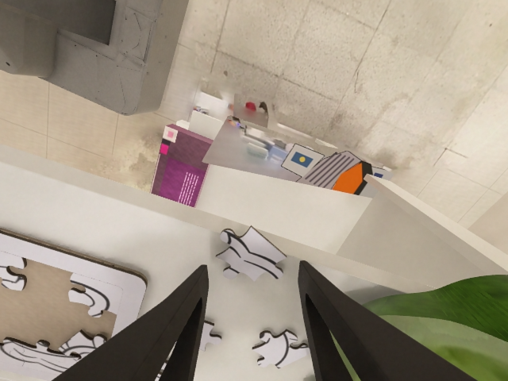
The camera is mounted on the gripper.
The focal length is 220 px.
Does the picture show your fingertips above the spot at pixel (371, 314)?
Yes

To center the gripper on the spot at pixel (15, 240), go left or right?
Left

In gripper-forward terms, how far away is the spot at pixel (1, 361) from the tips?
10 mm

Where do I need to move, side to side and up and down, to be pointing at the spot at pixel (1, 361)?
176 mm left; 88 mm down

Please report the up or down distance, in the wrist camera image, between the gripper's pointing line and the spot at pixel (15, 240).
14 mm up

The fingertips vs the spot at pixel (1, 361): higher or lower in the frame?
Higher

